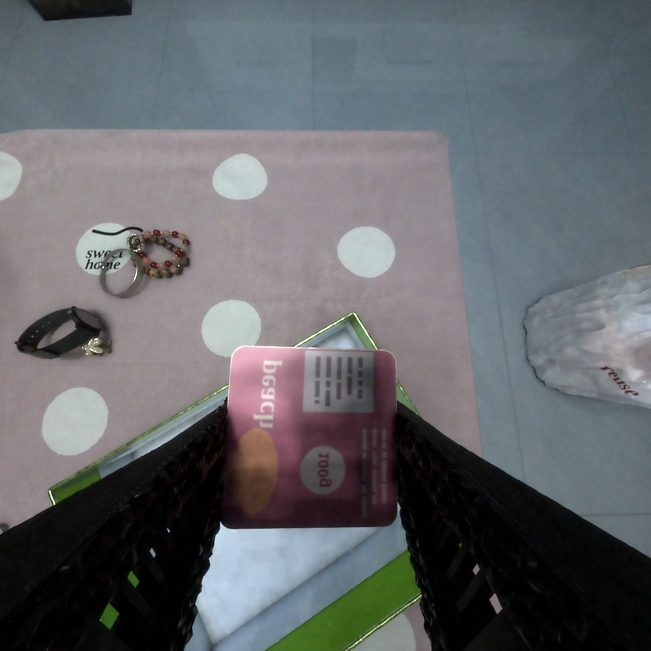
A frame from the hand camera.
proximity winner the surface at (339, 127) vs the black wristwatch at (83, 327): the black wristwatch at (83, 327)
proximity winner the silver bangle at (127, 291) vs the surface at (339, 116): the silver bangle at (127, 291)
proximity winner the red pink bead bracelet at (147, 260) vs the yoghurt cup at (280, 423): the yoghurt cup
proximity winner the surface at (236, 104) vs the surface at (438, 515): the surface at (438, 515)
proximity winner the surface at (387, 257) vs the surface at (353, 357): the surface at (353, 357)
